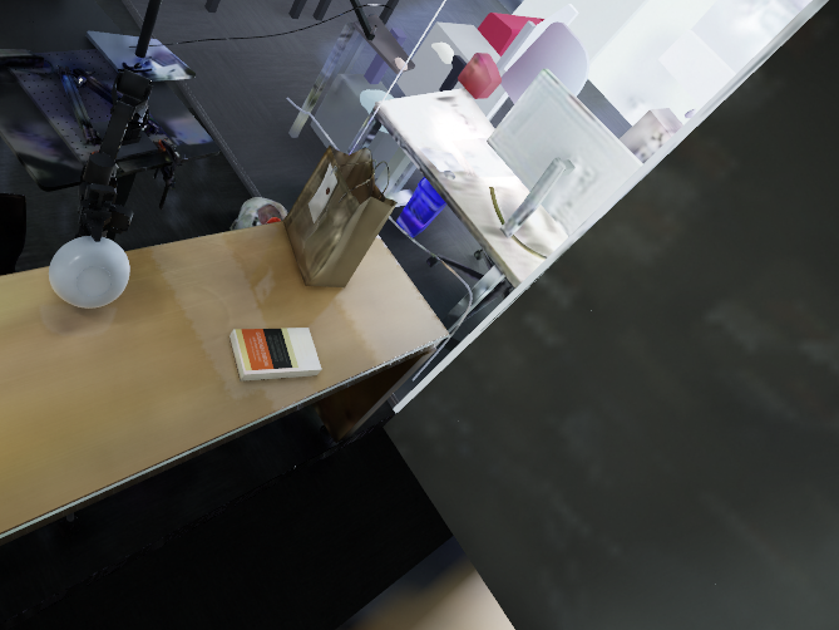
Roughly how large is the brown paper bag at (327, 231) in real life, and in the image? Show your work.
Actual size ≈ 39.5 cm
Edges: (301, 275), (372, 159)
Size in the image = √((372 - 301)² + (275 - 159)²) = 136 px
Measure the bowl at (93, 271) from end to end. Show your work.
Actual size ≈ 16.1 cm
Edges: (89, 235), (89, 308)
Size in the image = 308 - 235 = 73 px
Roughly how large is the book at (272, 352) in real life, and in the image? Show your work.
Actual size ≈ 21.9 cm
Edges: (233, 355), (315, 349)
Size in the image = √((315 - 233)² + (355 - 349)²) = 82 px
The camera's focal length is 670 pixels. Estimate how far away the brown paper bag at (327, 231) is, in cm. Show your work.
Distance from the camera = focal length × actual size / size in the image = 670 × 39.5 / 136 = 194.6 cm
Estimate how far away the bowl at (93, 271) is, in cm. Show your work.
Distance from the camera = focal length × actual size / size in the image = 670 × 16.1 / 73 = 147.8 cm
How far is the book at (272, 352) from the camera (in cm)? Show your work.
Distance from the camera = focal length × actual size / size in the image = 670 × 21.9 / 82 = 178.9 cm
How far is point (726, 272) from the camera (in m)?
1.749
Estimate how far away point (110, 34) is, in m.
2.253
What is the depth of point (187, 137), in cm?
216.7
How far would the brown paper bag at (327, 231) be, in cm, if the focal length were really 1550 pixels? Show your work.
Distance from the camera = focal length × actual size / size in the image = 1550 × 39.5 / 136 = 450.2 cm
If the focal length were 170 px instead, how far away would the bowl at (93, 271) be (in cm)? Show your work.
Distance from the camera = focal length × actual size / size in the image = 170 × 16.1 / 73 = 37.5 cm
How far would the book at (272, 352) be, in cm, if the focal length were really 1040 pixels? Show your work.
Distance from the camera = focal length × actual size / size in the image = 1040 × 21.9 / 82 = 277.8 cm
